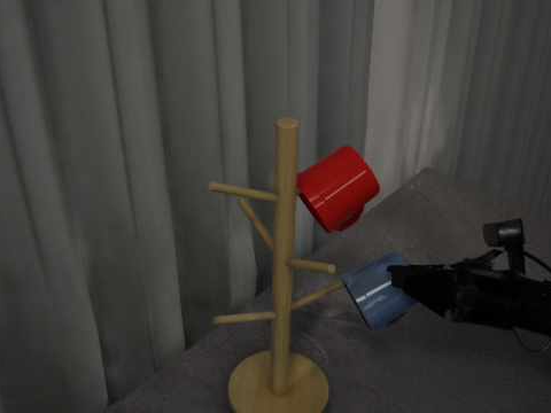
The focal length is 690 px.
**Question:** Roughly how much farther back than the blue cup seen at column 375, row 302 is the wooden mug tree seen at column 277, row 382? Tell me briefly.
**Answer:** Close to 12.2 centimeters.

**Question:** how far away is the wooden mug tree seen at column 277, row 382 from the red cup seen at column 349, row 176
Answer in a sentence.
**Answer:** It's about 29.6 centimeters.

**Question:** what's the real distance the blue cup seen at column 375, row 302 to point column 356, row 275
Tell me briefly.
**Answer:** Just about 3.7 centimeters.

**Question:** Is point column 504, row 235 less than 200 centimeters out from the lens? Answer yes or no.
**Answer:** yes

